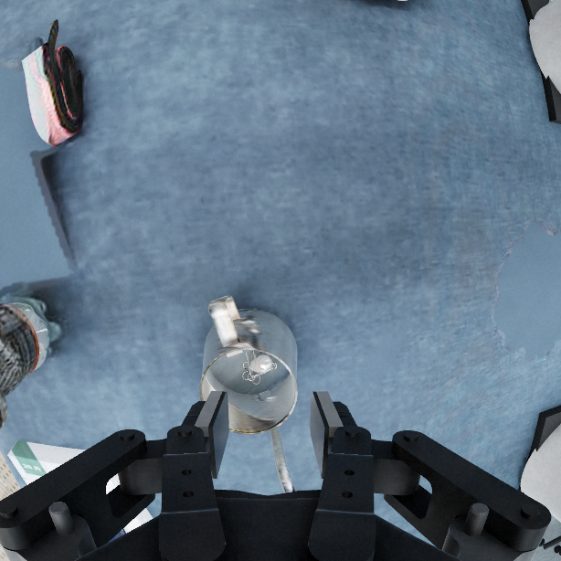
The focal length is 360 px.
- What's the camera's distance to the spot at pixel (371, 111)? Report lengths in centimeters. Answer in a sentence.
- The camera depth at the spot at pixel (371, 111) is 26.8 centimetres.
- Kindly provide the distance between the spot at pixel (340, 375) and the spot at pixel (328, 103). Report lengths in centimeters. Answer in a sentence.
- The vector from the spot at pixel (340, 375) to the spot at pixel (328, 103) has a length of 23.1 centimetres.
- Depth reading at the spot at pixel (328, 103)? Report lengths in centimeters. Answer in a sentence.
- The spot at pixel (328, 103) has a depth from the camera of 26.5 centimetres.
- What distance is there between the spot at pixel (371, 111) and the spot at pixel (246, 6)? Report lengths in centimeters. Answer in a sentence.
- A straight line from the spot at pixel (371, 111) to the spot at pixel (246, 6) would be 14.4 centimetres long.
